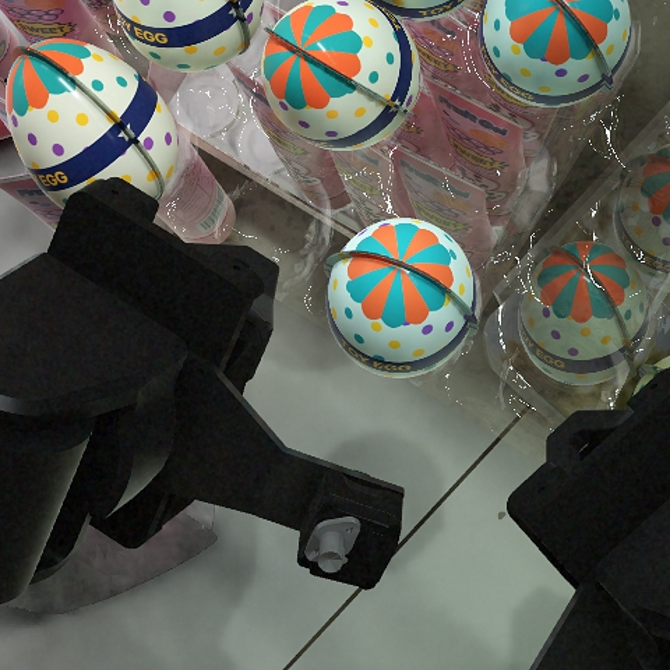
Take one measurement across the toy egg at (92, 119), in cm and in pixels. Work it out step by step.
True size ≈ 5.3 cm
Endpoints: (10, 128), (170, 112)
Apparent size = √((170 - 10)² + (128 - 112)²) = 161 px
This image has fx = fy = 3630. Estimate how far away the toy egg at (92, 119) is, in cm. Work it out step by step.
Depth = focal length · true size / apparent size = 3630 · 5.3 / 161 = 119.5 cm
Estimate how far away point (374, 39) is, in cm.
114.1
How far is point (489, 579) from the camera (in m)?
1.38
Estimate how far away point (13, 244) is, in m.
1.43
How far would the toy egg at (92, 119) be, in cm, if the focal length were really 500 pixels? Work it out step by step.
Depth = focal length · true size / apparent size = 500 · 5.3 / 161 = 16.5 cm
